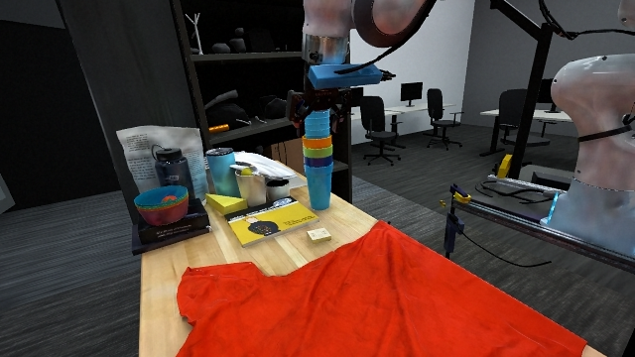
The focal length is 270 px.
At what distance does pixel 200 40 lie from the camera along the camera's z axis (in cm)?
169.6

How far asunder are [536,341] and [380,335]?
0.234 meters

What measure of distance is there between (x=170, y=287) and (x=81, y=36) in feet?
3.556

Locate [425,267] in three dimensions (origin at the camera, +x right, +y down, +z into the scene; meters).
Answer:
(0.231, 0.191, 0.585)

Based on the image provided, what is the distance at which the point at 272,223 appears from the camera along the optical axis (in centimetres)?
77.0

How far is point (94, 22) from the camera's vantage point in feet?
3.479

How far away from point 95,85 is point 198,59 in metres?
0.454

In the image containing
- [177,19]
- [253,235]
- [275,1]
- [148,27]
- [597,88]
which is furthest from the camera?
[275,1]

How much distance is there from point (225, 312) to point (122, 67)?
1.177m

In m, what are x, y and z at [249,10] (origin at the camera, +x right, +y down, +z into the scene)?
(-0.445, -1.102, 1.784)

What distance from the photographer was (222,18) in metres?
1.721

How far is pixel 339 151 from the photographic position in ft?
6.773

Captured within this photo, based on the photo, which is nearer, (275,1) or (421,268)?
(421,268)

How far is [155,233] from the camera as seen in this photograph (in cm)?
69.7

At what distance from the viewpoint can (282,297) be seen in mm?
524

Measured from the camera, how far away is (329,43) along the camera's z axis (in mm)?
489
